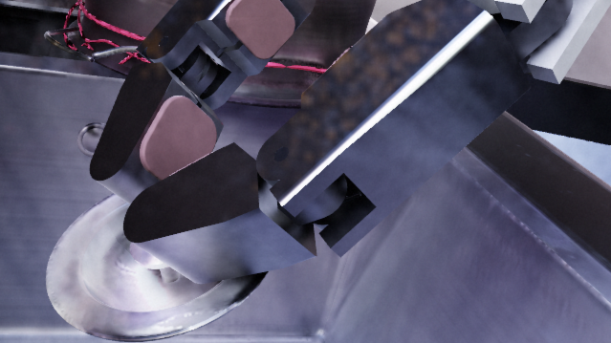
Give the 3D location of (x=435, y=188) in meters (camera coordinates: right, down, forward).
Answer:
(0.081, 0.010, 0.446)

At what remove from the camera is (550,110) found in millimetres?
908

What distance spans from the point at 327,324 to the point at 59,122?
26.7cm

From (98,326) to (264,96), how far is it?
23.4 cm

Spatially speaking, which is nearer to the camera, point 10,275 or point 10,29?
point 10,275

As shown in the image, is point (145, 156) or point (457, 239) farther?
point (457, 239)

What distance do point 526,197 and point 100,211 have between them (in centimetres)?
24.8

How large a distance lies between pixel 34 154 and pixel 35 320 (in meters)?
0.129

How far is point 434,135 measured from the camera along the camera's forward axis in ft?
0.659

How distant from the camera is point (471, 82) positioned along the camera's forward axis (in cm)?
19.5

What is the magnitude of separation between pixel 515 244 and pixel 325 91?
0.695 feet

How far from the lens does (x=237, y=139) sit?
18.29 inches

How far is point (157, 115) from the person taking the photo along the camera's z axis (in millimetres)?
245

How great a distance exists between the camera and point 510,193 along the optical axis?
1.338 feet

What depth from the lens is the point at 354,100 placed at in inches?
7.65

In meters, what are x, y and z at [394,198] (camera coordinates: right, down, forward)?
(0.026, 0.008, 0.209)

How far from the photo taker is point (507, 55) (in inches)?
7.68

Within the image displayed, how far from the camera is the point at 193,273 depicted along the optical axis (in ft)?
0.754

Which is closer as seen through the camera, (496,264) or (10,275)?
(496,264)

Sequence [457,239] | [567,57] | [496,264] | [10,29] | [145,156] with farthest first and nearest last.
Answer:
[10,29]
[457,239]
[496,264]
[145,156]
[567,57]

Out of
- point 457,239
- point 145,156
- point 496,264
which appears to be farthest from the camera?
point 457,239

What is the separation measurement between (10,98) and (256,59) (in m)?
0.203

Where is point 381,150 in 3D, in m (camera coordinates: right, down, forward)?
(0.021, -0.006, 0.195)
